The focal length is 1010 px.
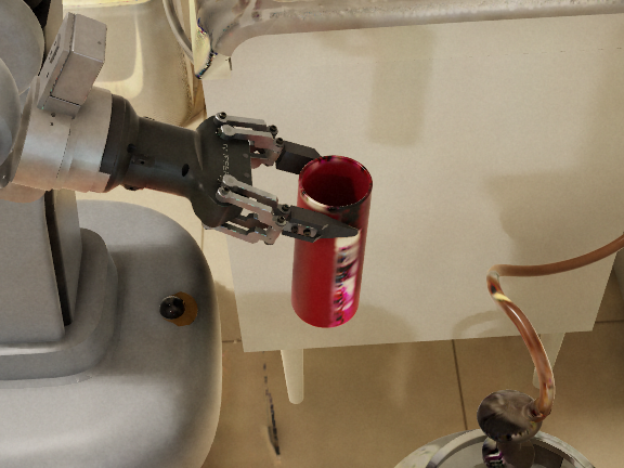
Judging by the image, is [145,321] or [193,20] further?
[145,321]

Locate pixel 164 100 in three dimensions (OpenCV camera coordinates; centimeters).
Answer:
(-31.7, -28.7, 215.9)

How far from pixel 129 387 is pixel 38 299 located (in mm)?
207

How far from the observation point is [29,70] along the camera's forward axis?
40.79 inches

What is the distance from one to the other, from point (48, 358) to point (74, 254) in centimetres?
15.5

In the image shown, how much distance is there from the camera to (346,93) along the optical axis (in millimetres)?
1185

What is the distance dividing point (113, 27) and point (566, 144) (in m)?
1.058

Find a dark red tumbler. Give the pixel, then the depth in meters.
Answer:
[345,179], 0.793 meters

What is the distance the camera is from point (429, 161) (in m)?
1.282

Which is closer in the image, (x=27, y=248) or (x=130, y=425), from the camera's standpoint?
(x=27, y=248)

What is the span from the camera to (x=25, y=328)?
4.705ft

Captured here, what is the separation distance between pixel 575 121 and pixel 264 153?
582 millimetres

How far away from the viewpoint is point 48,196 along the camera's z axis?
126.5 centimetres

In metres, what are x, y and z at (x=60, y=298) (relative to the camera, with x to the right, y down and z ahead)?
(-0.356, 0.091, 1.427)

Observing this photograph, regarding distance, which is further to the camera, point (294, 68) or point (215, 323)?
point (215, 323)

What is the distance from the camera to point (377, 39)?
3.694 ft

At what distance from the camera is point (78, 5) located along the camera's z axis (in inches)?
76.61

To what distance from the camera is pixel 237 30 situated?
1097 mm
